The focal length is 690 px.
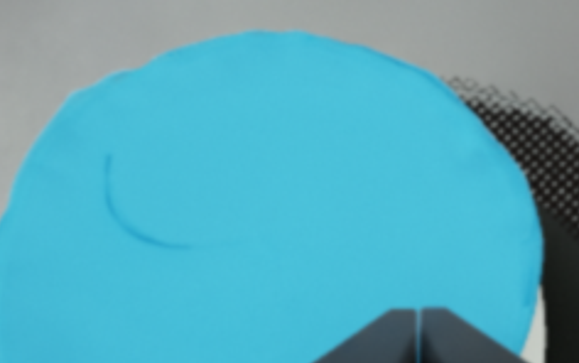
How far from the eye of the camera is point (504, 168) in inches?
7.34

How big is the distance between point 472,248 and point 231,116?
0.075 metres

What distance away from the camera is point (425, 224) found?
183mm

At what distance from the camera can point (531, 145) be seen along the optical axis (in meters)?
0.299

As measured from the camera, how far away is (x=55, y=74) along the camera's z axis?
1.411 feet

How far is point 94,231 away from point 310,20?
11.02 inches

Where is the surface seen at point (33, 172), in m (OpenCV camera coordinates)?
(-0.064, -0.002, 0.193)

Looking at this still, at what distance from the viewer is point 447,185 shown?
0.187 meters

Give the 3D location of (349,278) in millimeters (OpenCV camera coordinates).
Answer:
(16, 25, 180)

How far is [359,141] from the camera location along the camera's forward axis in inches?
7.58

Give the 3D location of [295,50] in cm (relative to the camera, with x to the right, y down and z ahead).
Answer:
(0.3, -3.7, 20.1)

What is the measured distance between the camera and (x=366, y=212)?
0.609 ft

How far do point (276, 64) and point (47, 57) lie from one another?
0.886 feet

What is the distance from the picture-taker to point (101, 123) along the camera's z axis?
0.198 m

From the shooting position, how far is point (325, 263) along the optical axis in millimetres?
182
